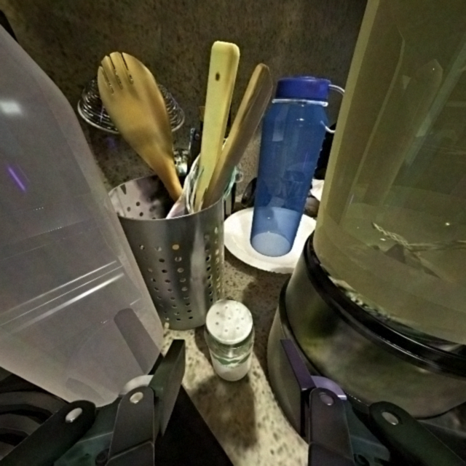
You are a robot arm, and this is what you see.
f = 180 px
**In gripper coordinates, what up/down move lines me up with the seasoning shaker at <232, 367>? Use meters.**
down: 0.051 m

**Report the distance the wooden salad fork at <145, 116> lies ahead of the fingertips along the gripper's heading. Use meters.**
0.055 m

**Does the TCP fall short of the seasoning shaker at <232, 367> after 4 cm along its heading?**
yes

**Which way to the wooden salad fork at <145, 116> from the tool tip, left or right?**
left

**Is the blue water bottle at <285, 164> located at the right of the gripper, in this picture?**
yes

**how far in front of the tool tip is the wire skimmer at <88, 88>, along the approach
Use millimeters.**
110 mm

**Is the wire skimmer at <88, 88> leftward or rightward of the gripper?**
left

